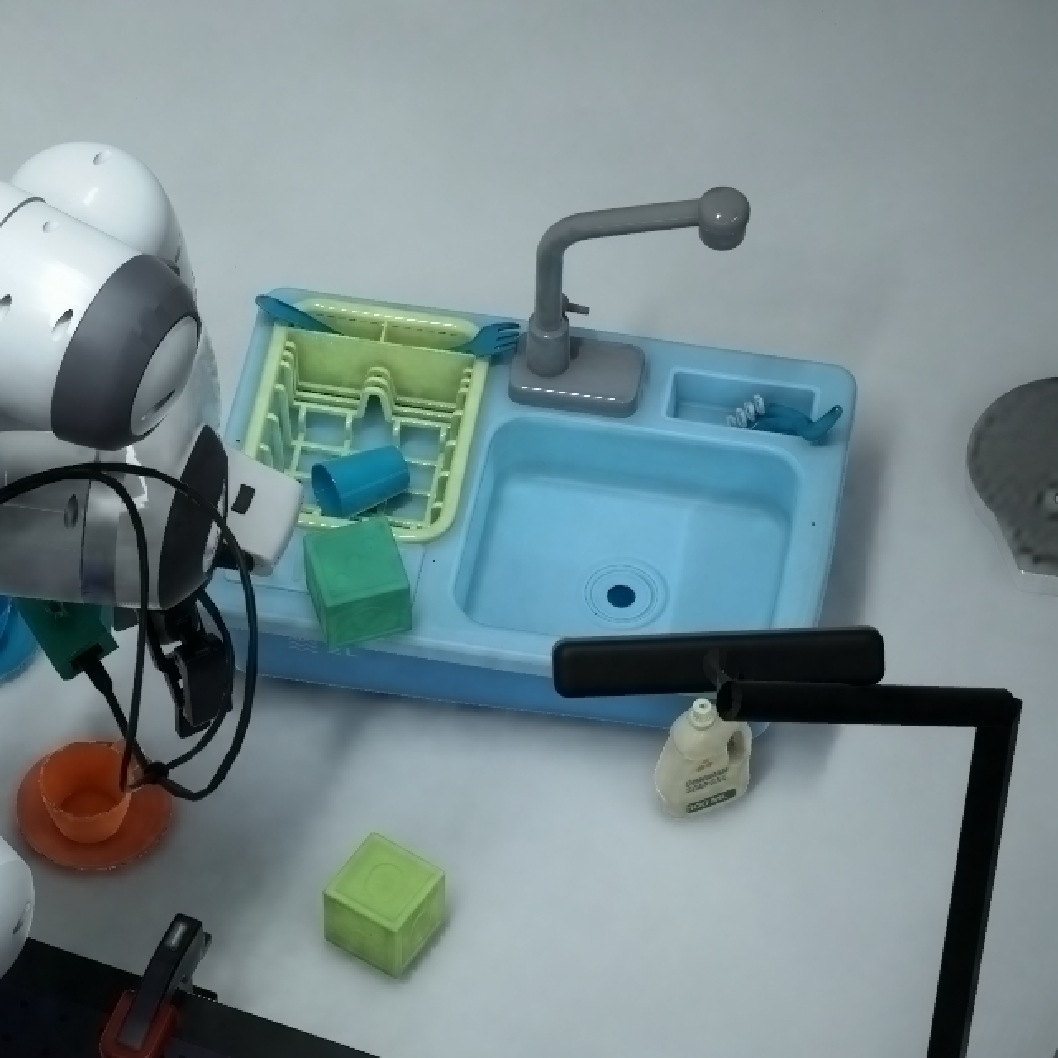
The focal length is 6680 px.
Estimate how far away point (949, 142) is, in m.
4.495
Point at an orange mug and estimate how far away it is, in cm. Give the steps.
Location: (83, 799)
Endpoints: (80, 742), (89, 842)
Apparent span = √((89 − 80)² + (842 − 742)²) = 100 px
True span ≈ 6.3 cm
Depth = focal length × true span ÷ apparent span = 6680 × 6.3 ÷ 100 = 420.8 cm
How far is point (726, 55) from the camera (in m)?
4.549
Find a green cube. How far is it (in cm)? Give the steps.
Location: (366, 605)
Endpoints: (343, 525), (371, 639)
Apparent span = √((371 − 343)² + (639 − 525)²) = 117 px
True span ≈ 7.4 cm
Depth = focal length × true span ÷ apparent span = 6680 × 7.4 ÷ 117 = 422.5 cm
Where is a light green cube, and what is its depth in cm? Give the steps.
Location: (367, 906)
Endpoints: (355, 955), (413, 854)
Apparent span = √((413 − 355)² + (955 − 854)²) = 116 px
True span ≈ 7.3 cm
Depth = focal length × true span ÷ apparent span = 6680 × 7.3 ÷ 116 = 420.4 cm
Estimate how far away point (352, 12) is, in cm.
458.2
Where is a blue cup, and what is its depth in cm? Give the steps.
Location: (376, 475)
Endpoints: (314, 495), (408, 471)
Apparent span = √((408 − 314)² + (495 − 471)²) = 97 px
True span ≈ 6.3 cm
Depth = focal length × true span ÷ apparent span = 6680 × 6.3 ÷ 97 = 433.9 cm
